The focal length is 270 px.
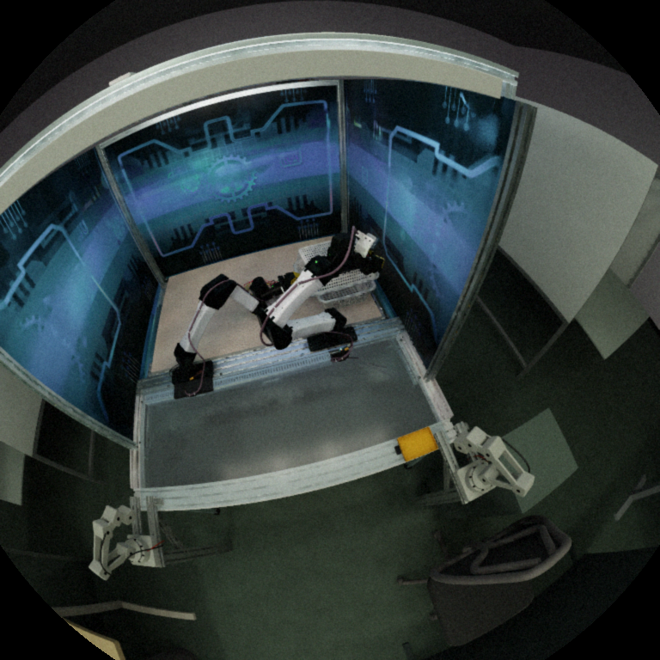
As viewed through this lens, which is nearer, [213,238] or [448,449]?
[448,449]

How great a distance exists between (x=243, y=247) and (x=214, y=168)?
0.525m

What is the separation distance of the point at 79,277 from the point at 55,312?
0.215 metres

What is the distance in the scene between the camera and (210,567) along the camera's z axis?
3.486 ft

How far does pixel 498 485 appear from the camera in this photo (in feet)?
1.810

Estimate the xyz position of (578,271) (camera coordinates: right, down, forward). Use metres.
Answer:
(1.347, -0.319, 1.006)

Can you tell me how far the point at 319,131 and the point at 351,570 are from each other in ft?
7.653

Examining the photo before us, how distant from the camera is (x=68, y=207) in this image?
0.628 metres

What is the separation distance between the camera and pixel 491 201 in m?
0.465

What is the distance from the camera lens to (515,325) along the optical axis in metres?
2.053

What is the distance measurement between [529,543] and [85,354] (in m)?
1.670

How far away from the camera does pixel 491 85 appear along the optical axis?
0.781 feet

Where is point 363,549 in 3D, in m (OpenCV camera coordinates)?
(0.189, 1.223, 1.157)

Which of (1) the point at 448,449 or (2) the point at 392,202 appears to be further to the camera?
(2) the point at 392,202

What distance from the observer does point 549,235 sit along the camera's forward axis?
1.144m

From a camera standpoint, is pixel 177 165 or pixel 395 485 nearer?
pixel 177 165

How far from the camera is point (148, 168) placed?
973 mm
